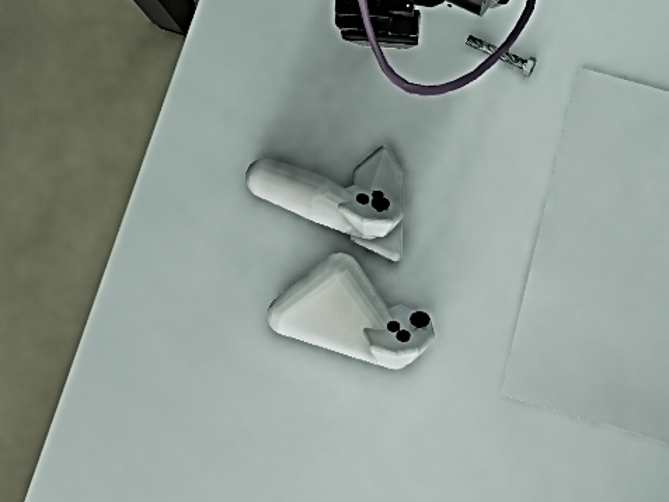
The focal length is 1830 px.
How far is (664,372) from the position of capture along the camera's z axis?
1531mm

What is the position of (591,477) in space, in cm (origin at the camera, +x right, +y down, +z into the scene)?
(21.4, 18.9, 153.1)

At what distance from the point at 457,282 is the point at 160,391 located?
0.27m

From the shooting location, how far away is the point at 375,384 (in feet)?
5.08

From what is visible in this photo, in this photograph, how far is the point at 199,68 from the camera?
62.26 inches

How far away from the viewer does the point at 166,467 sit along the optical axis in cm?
155.7

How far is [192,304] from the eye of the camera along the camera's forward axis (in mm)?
1566

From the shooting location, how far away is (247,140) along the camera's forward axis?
1.57 meters

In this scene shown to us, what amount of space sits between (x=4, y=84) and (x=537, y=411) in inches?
42.24

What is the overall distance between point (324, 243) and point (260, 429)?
166 millimetres

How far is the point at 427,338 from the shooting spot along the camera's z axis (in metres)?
1.51

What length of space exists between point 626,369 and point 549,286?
0.310 ft

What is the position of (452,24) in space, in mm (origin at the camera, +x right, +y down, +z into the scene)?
(101, -195, 1568)

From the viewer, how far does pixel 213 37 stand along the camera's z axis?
5.193 feet

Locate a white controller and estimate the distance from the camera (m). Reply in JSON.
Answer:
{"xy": [383, 331], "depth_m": 1.512}
